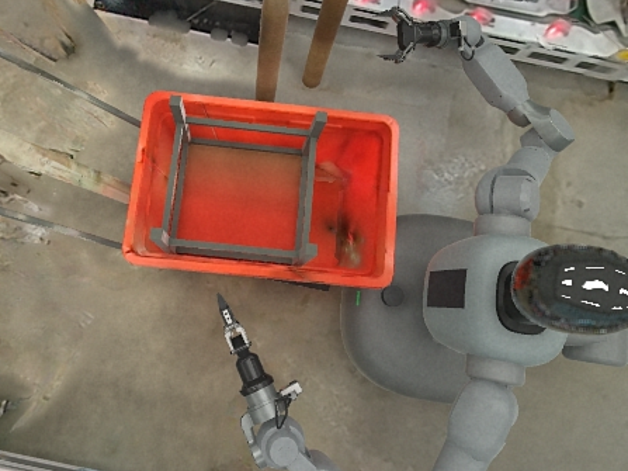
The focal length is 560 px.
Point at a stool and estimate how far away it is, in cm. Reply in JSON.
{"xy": [256, 218], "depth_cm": 163.3}
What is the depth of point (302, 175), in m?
1.654
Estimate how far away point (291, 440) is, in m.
1.048
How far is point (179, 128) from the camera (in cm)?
147.6
